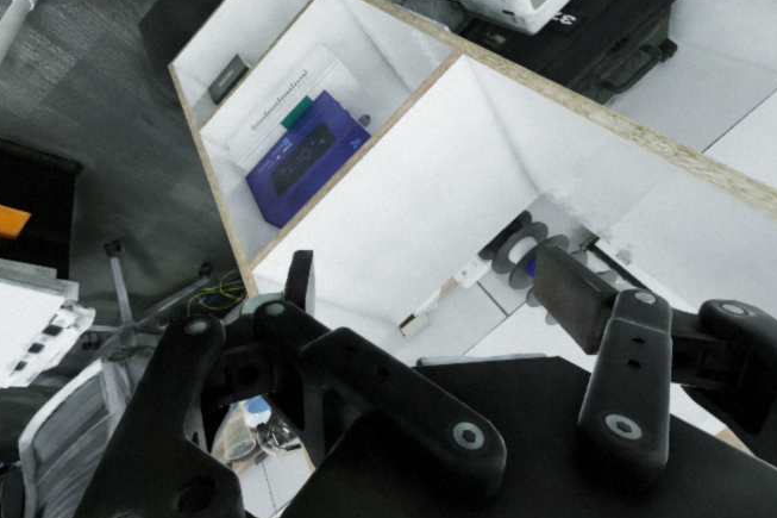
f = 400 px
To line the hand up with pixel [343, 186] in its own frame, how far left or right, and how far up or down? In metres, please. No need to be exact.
left 0.03; down 0.03
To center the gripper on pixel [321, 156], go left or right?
left
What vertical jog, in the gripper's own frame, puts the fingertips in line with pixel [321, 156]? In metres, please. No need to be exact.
down 0.03
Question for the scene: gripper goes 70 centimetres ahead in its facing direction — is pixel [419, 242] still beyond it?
No
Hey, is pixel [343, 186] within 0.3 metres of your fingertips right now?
Yes
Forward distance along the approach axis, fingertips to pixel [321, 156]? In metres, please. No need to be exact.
0.36
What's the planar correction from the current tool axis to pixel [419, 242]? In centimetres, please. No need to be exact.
right 7; down 13
